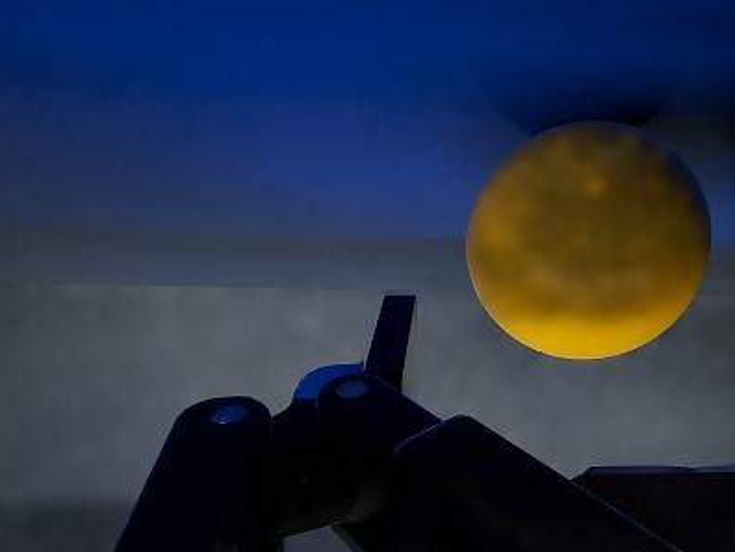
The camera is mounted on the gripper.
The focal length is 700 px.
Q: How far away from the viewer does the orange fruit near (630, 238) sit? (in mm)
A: 151
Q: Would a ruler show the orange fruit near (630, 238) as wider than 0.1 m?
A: No
